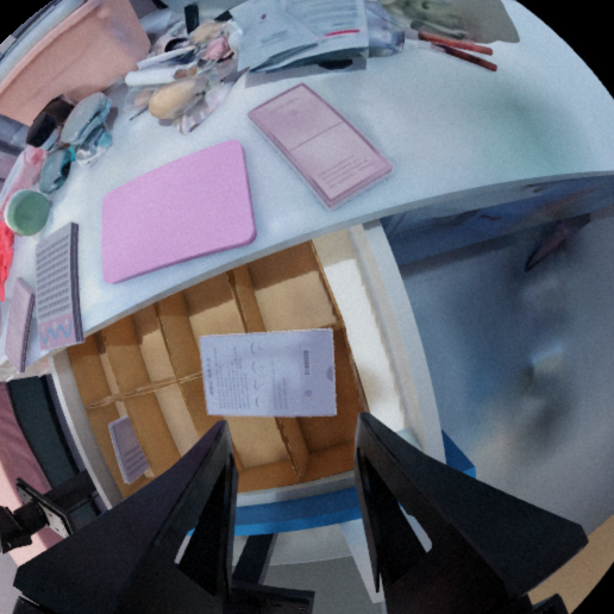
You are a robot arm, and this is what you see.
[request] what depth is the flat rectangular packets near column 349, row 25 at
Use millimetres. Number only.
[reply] 196
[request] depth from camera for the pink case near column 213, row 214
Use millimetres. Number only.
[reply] 229
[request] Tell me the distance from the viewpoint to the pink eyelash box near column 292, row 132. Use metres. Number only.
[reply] 0.226
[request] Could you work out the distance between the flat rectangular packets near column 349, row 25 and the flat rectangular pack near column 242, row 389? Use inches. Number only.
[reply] 17.3
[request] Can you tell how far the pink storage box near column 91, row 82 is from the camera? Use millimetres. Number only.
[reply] 238
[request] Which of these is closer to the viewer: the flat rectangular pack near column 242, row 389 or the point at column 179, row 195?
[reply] point at column 179, row 195
